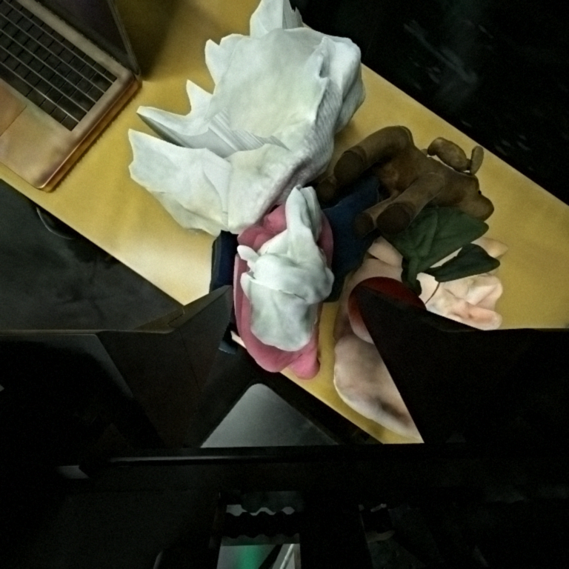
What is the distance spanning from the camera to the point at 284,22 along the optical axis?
0.182 m

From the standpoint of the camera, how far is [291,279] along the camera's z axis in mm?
92

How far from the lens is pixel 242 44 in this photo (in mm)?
155

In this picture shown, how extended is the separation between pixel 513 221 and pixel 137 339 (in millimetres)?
461

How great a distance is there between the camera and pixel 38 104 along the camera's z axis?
0.810 feet

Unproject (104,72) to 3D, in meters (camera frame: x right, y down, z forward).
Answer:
(-0.255, -0.300, 0.252)

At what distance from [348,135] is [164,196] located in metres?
0.274

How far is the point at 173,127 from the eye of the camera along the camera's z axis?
7.17 inches

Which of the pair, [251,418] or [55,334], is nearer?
[55,334]

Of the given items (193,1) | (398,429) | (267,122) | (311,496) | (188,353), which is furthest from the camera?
(193,1)

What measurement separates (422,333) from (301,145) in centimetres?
17.4

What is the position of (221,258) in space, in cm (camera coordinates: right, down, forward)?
(-7.2, -3.0, 20.3)

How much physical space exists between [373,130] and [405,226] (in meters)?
0.212

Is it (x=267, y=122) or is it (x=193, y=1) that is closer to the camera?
(x=267, y=122)

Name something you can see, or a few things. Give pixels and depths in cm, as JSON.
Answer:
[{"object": "brown plush moose", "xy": [449, 189], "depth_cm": 20.6}, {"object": "white cloth", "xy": [277, 97], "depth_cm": 15.4}]

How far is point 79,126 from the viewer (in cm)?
24.8

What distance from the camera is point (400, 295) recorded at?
0.169 metres

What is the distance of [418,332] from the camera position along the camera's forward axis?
6.7cm
